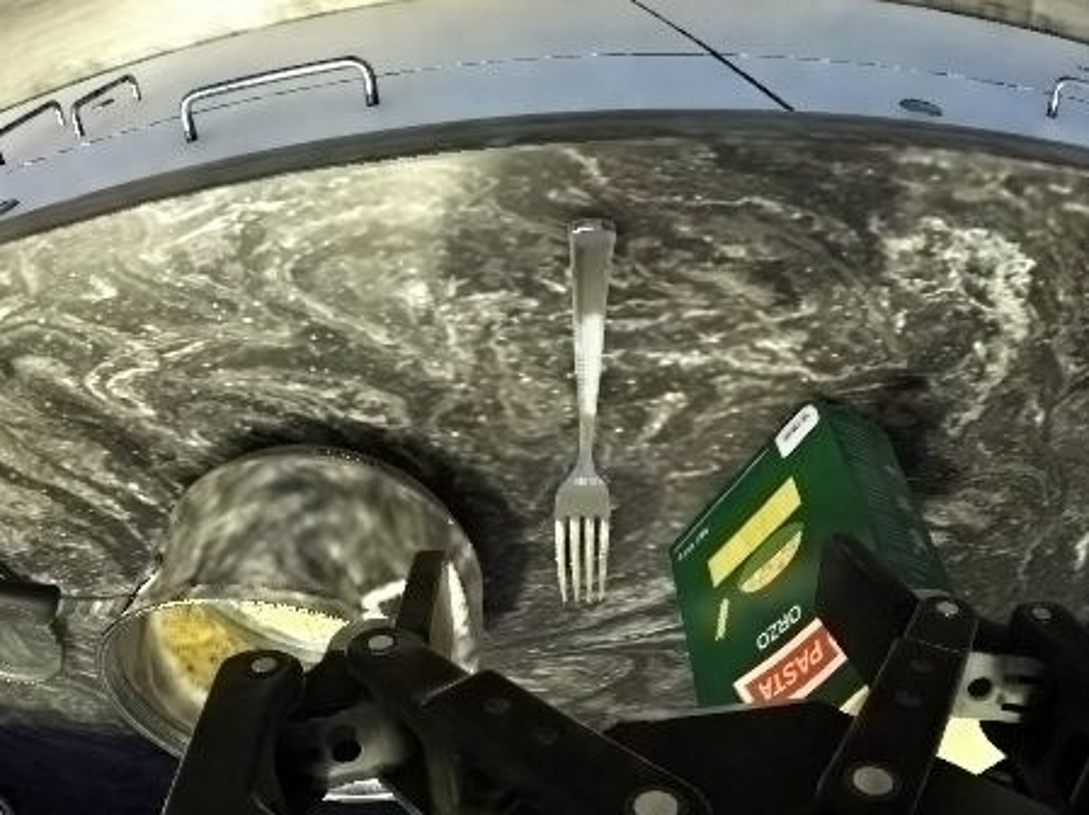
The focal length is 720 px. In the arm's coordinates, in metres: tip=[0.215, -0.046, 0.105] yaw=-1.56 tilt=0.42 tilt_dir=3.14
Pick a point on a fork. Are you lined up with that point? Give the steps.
Fork: at (593, 268)
Where the gripper would land: (590, 305)
Error right in the picture ~ 0.000 m
Error up in the picture ~ 0.016 m
Picture right, in the arm's axes = (cos(yaw), sin(yaw)) = (cos(-1.56), sin(-1.56)) = (0.011, -1.000)
Picture up, in the arm's axes = (-sin(yaw), cos(yaw)) = (1.000, 0.011)
Move = error right * picture right + error up * picture up = 0.000 * (0.011, -1.000) + 0.016 * (1.000, 0.011) = (0.016, 0.000) m
New position = tip + move = (0.215, -0.046) + (0.016, 0.000) = (0.231, -0.046) m
Distance to move = sqrt(0.016**2 + 0.000**2) = 0.016 m
Lined up (within 0.02 m)? 0.016 < 0.02, so yes
